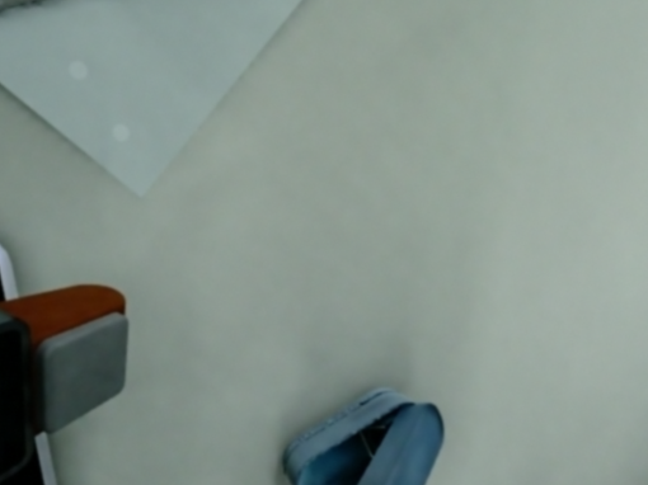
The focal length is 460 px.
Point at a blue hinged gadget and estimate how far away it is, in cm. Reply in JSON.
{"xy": [342, 469], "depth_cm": 20.6}
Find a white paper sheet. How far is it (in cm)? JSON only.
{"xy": [145, 103], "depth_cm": 16.9}
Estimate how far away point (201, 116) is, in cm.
17.5
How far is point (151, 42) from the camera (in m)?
0.166
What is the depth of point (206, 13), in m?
0.169
